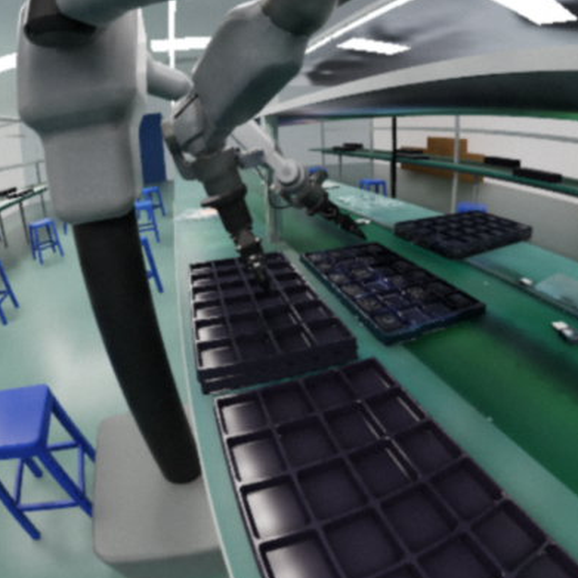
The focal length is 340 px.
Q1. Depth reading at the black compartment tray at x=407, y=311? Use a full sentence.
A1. Measured from the camera, the black compartment tray at x=407, y=311 is 646mm away.

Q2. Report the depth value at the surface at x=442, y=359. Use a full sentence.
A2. The surface at x=442, y=359 sits 512mm from the camera.

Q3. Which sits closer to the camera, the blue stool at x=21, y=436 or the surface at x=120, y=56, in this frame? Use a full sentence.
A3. Of the blue stool at x=21, y=436 and the surface at x=120, y=56, the camera is closer to the surface at x=120, y=56.

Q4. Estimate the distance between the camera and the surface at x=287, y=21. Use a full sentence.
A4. Along the camera's viewing axis, the surface at x=287, y=21 is 244mm out.

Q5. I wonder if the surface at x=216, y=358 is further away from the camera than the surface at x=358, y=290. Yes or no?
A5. no

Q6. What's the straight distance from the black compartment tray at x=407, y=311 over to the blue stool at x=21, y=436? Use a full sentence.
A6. From the black compartment tray at x=407, y=311 to the blue stool at x=21, y=436 it is 1027mm.

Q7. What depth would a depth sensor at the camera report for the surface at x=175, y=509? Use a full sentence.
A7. The image puts the surface at x=175, y=509 at a depth of 739mm.

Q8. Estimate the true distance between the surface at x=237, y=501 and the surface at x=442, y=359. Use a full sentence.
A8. Measured in 3D, the distance from the surface at x=237, y=501 to the surface at x=442, y=359 is 379mm.

